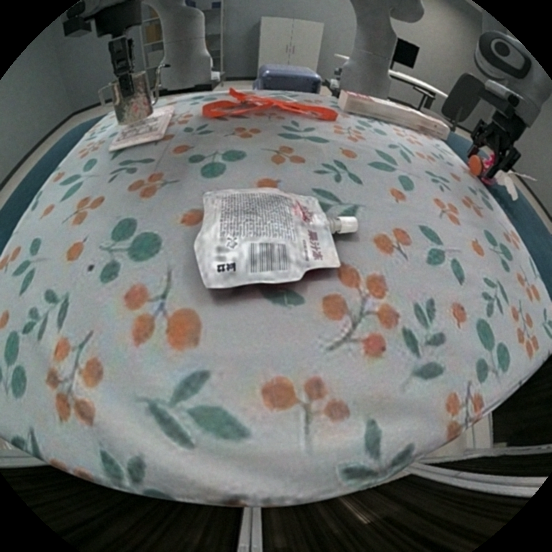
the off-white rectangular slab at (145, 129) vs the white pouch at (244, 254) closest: white pouch
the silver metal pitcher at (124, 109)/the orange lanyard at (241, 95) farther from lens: orange lanyard
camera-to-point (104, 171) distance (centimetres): 25
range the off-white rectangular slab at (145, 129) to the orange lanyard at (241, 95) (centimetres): 21
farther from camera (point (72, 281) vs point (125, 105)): point (125, 105)
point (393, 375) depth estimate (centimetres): 15
